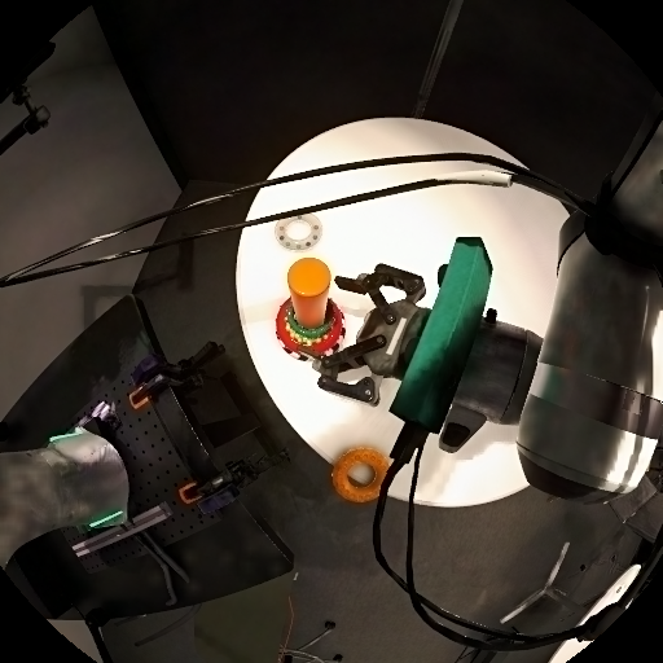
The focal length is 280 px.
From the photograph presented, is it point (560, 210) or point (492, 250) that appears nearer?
point (492, 250)

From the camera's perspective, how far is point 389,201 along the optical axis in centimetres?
50.0

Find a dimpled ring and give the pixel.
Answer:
(339, 484)

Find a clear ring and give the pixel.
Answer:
[312,236]

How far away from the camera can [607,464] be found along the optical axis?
0.230 ft

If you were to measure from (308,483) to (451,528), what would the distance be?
0.936m

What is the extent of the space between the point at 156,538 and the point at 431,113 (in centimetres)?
164.1

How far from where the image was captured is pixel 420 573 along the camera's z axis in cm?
121.7

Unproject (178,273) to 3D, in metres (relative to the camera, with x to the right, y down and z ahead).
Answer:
(-0.973, -0.365, 1.564)

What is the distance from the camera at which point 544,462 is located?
0.098 metres

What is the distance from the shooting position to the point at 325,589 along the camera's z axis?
117.2 cm

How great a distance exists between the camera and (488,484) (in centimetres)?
38.9

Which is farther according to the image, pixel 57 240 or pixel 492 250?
pixel 57 240

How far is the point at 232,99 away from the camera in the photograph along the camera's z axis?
1015 mm

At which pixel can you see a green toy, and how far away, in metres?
(326, 324), 0.348 metres

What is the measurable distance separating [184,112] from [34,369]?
5.231 feet

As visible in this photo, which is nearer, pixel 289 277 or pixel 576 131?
pixel 289 277

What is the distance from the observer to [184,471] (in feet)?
1.221

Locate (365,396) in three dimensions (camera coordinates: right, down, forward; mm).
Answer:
(31, 59, 246)

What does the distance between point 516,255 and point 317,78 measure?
1.110 metres
